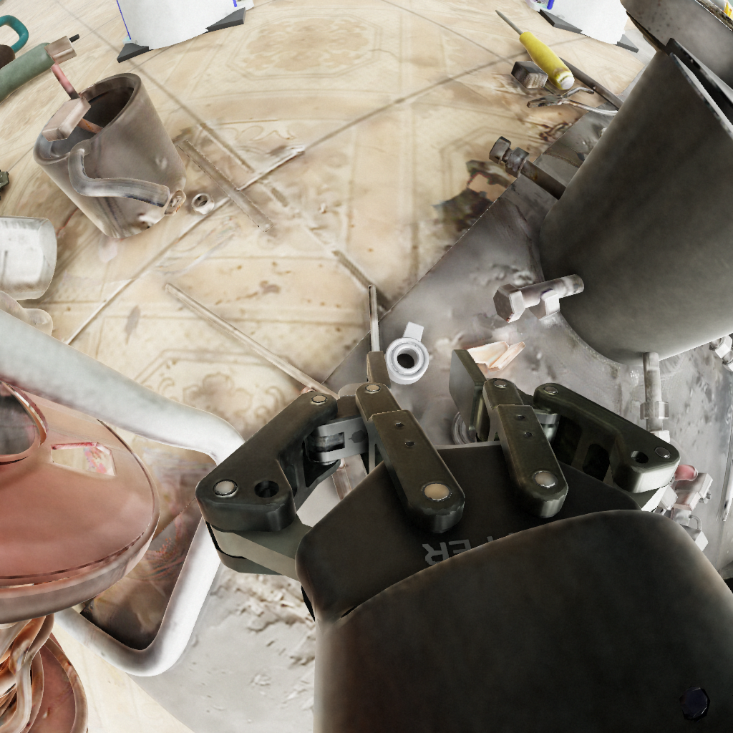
* **the long thin metal rod at (252, 344) alignment move from the gripper's centerline (centimeters; use signs: + is right and up):** -8.5, +0.1
* **the spot at pixel (492, 226) offset from gripper (L/R) (centimeters; use signs: + is right):** +6.4
* **alignment offset from the tool axis to the spot at pixel (557, 262) (centimeters; count right and up as positive):** +9.4, +4.8
* **the cream angled bracket at (493, 355)/the spot at pixel (303, 278) closer to jaws:** cream angled bracket at (493, 355)
* **the spot at pixel (557, 262) depth along approach from the jaw tips (centimeters):** 4.6
